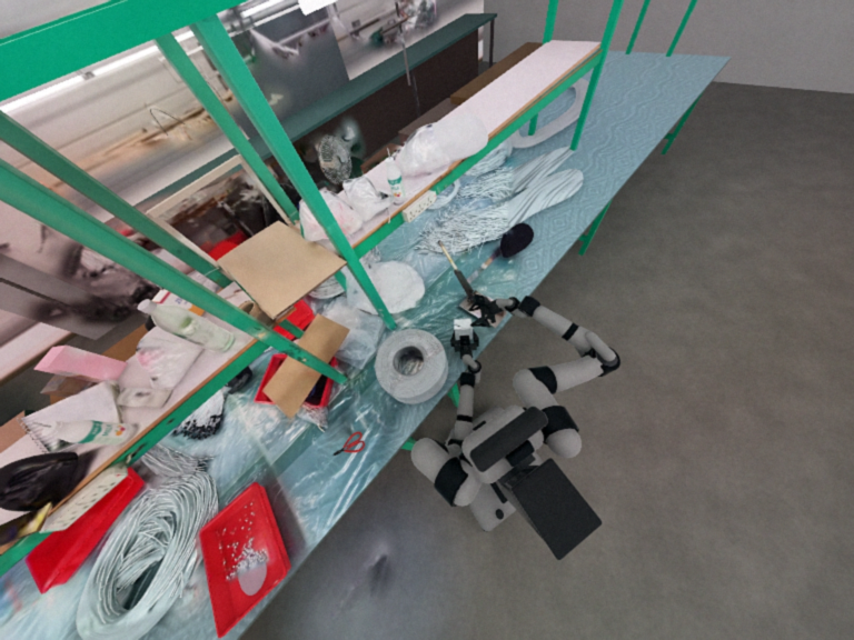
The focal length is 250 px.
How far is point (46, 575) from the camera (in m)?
0.991
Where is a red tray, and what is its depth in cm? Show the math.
Pixel: (218, 551)
Edges: (204, 566), (285, 551)
Size in pixels = sqrt((285 - 204)^2 + (566 - 551)^2) = 82 px
True size ≈ 28.9 cm
Depth = focal length * true size / size in pixels = 250 * 28.9 / 82 = 88.1 cm
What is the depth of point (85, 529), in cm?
108.0
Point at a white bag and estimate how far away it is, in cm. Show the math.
Pixel: (358, 190)
Edges: (356, 177), (380, 210)
Size in pixels = sqrt((380 - 356)^2 + (210 - 177)^2) = 41 px
True size ≈ 15.4 cm
Depth = focal length * true size / size in pixels = 250 * 15.4 / 41 = 93.9 cm
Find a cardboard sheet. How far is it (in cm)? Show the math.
Pixel: (271, 282)
Edges: (244, 291), (311, 241)
Size in pixels = sqrt((311 - 244)^2 + (291 - 241)^2) = 84 px
True size ≈ 27.1 cm
Depth = focal length * true size / size in pixels = 250 * 27.1 / 84 = 80.7 cm
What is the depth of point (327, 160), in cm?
204.7
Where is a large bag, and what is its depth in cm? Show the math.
Pixel: (425, 158)
Edges: (399, 158), (485, 127)
Size in pixels = sqrt((485 - 399)^2 + (158 - 127)^2) = 91 px
True size ≈ 37.0 cm
Depth = focal length * true size / size in pixels = 250 * 37.0 / 91 = 101.6 cm
